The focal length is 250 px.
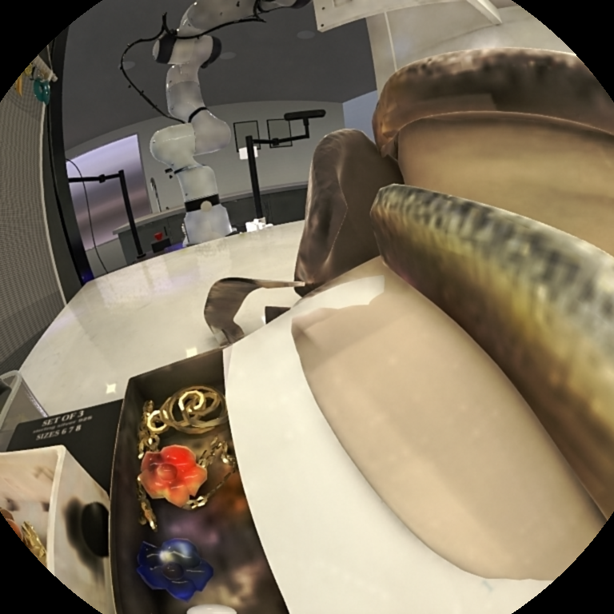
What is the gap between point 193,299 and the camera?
0.259 metres

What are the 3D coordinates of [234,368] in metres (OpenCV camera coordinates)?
(-0.022, 0.018, 0.072)

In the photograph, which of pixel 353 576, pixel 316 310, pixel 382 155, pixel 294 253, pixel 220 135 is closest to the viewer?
pixel 353 576

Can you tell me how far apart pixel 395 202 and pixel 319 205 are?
0.027 meters

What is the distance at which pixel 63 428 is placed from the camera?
0.243 ft

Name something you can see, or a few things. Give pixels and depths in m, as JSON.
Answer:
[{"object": "red flower-shaped jewellery", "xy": [185, 475], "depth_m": 0.052}, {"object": "gold jewellery", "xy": [148, 422], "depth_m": 0.073}, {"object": "blue flower-shaped jewellery", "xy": [173, 561], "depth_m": 0.032}]

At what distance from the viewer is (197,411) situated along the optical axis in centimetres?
7.8

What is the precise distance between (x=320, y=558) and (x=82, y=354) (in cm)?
27.5

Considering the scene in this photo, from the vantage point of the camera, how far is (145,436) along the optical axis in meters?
0.070

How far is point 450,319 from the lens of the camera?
0.206 feet

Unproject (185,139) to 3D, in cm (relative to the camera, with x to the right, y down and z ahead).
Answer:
(-34.4, -47.2, 55.1)

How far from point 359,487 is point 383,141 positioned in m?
0.130

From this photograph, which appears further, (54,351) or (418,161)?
(54,351)

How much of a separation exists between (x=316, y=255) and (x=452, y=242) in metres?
0.050

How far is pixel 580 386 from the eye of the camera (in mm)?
21

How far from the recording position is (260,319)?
0.210m

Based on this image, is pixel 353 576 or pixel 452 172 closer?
pixel 353 576

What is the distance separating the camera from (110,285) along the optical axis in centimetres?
35.1
